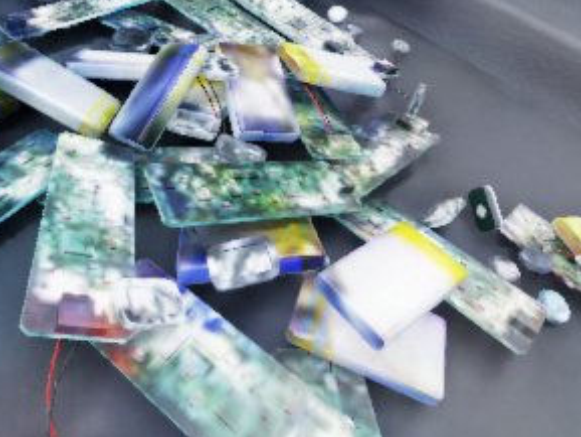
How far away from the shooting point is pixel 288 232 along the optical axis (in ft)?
0.319

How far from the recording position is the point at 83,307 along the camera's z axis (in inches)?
2.83

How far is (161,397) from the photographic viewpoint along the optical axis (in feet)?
0.255

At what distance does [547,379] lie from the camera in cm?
11.4

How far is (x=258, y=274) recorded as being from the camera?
0.085 m

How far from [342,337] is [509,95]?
0.137 metres

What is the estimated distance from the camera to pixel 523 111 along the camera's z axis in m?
0.179

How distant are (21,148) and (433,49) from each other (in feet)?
0.535

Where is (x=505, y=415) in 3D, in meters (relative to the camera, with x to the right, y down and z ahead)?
(0.042, 0.038, 0.106)

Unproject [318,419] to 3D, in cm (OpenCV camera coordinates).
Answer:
(0.3, 3.2, 8.1)

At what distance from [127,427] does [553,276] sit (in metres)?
0.112

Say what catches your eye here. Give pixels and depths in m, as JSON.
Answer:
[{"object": "board", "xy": [256, 395], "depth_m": 0.081}]

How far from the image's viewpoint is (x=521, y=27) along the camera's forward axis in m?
0.174

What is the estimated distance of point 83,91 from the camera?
0.359ft
